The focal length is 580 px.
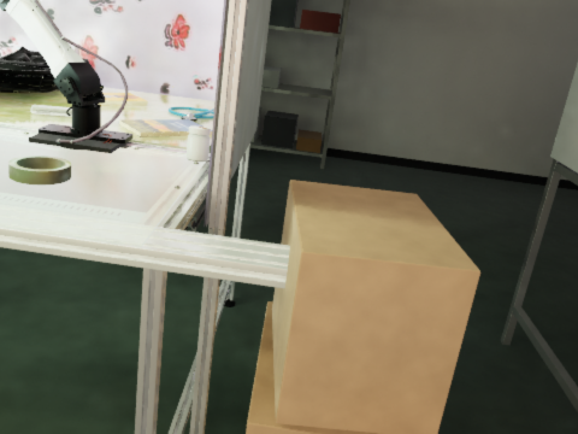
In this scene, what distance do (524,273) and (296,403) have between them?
1494 mm

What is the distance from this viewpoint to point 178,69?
6.676 ft

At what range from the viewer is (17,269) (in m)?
2.326

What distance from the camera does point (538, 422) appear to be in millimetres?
1862

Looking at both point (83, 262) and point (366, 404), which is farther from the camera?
point (83, 262)

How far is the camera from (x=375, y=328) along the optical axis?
93.8cm

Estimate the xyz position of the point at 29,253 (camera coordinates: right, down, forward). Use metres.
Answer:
(-1.122, 0.159, 2.474)

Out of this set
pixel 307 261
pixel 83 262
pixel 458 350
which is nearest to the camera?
pixel 307 261

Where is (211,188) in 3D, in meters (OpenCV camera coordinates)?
(-0.151, -0.055, 1.126)

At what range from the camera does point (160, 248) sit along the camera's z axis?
808mm

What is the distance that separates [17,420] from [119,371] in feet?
1.100

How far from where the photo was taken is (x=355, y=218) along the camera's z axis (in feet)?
3.512

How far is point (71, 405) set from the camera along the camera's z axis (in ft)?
5.309

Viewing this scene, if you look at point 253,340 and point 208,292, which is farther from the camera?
point 253,340

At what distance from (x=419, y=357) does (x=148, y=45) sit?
151.1 centimetres

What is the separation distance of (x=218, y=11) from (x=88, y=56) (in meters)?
0.491

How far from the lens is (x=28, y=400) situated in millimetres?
1610
